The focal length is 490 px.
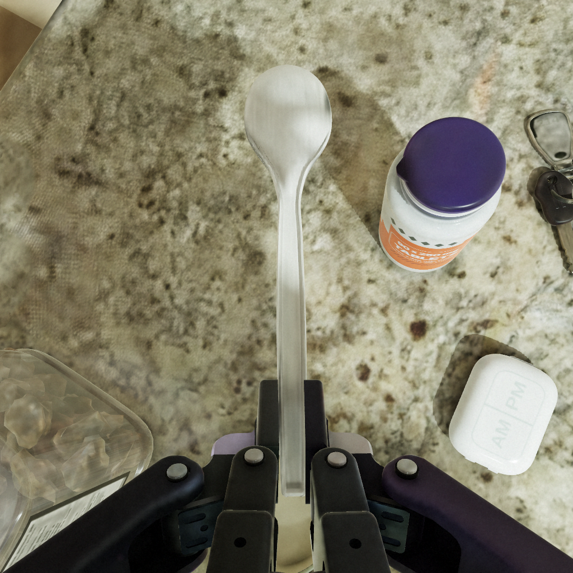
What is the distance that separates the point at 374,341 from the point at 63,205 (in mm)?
228

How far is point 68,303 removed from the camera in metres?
0.323

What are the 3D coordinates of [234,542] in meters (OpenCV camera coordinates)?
(-0.010, 0.051, 0.098)

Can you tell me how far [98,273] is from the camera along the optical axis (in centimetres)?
32.3

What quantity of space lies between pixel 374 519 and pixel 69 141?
13.02 inches

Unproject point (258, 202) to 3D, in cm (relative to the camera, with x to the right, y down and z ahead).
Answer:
(-1.8, -5.4, 31.6)

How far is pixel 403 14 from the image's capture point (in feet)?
1.060

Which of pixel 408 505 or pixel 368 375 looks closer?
pixel 408 505

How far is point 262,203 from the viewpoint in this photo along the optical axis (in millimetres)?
315

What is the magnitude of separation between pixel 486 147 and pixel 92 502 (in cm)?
23.8

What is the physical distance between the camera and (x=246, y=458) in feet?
0.408

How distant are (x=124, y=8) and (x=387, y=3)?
7.38 inches

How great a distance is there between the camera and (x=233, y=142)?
0.325 metres

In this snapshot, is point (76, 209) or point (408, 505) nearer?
point (408, 505)

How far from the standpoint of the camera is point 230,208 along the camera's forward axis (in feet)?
1.042

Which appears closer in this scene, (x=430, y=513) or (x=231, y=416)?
(x=430, y=513)

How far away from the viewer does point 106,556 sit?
0.335 ft

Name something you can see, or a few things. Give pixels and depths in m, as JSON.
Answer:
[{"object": "spoon", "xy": [285, 142], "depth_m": 0.186}]
